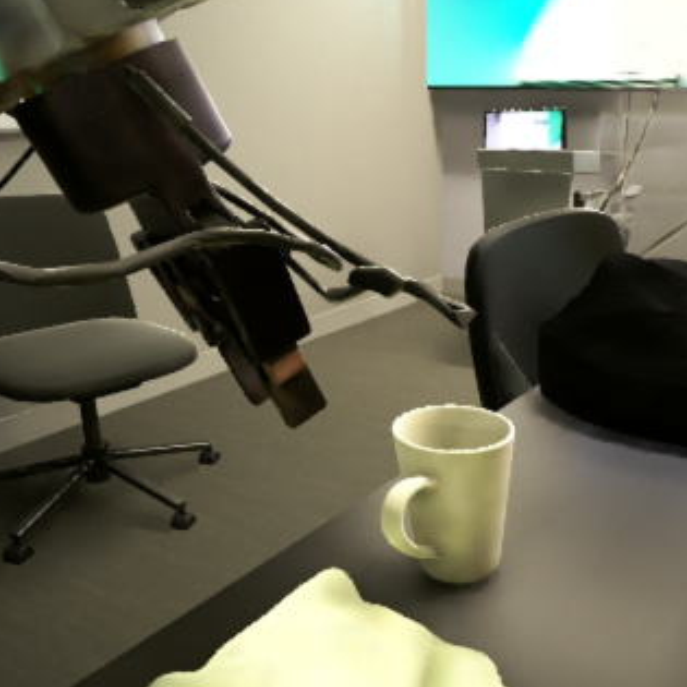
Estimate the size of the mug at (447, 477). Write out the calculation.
Real size: about 12.5 cm
Opposite edges: (436, 577), (456, 405)
Apparent size = sqrt((456 - 436)^2 + (577 - 405)^2) = 173 px
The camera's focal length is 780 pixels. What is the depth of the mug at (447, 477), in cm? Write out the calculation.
Distance from the camera = focal length * real size / apparent size = 780 * 12.5 / 173 = 56.4 cm
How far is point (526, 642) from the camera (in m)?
0.507
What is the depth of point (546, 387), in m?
0.897
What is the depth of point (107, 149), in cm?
30.7
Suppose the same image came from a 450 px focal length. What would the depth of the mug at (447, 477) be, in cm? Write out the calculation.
Distance from the camera = focal length * real size / apparent size = 450 * 12.5 / 173 = 32.5 cm
